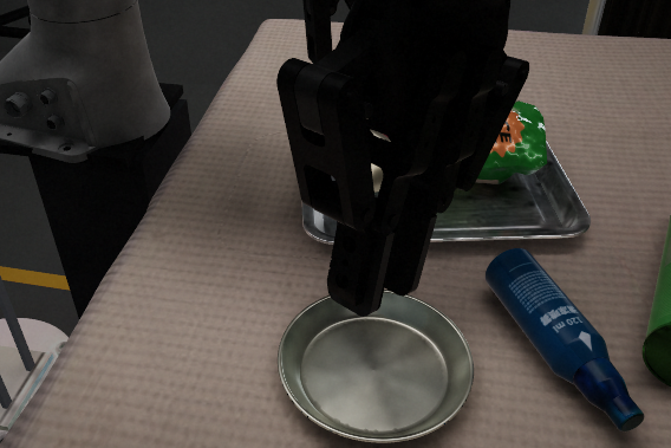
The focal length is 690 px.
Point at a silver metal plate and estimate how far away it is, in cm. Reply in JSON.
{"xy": [397, 372], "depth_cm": 50.4}
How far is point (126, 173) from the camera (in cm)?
76.0
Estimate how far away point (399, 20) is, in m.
0.21
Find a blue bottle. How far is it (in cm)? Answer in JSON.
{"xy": [542, 326], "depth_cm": 49.5}
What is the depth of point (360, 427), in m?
0.47
